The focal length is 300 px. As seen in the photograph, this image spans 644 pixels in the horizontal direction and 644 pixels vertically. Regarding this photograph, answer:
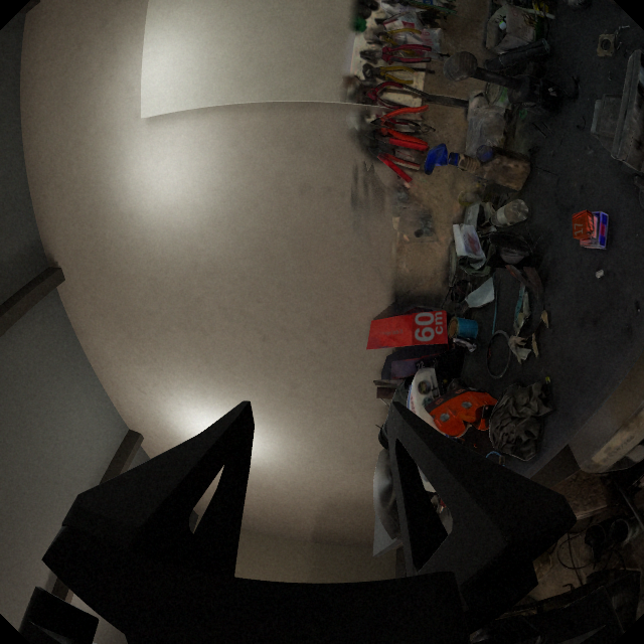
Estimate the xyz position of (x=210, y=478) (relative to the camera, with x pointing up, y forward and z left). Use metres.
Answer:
(-0.040, 0.066, 0.029)

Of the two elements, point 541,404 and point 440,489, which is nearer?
point 440,489

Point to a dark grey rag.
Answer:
[511,426]

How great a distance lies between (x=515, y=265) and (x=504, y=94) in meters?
0.480

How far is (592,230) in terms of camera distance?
0.309 metres

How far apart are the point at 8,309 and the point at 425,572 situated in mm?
1752

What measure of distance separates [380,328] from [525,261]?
2.039 feet

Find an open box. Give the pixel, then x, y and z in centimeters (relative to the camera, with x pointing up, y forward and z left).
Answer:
(510,42), at (66.9, 38.4, -45.2)

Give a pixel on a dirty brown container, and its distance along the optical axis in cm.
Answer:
(517, 166), 52.3 cm

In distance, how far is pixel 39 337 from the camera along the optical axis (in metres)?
1.197

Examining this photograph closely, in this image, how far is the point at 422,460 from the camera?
0.073 meters

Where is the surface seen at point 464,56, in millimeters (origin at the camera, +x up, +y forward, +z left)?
(506, 364, -272)

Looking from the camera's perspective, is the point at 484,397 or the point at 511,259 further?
the point at 484,397

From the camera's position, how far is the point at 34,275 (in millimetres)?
1110

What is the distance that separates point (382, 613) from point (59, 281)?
1909mm

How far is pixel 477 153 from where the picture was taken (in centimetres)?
56.0

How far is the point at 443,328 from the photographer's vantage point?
0.864m

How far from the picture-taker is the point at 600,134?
0.691 feet

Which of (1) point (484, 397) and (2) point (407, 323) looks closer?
(1) point (484, 397)

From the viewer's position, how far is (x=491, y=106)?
589mm
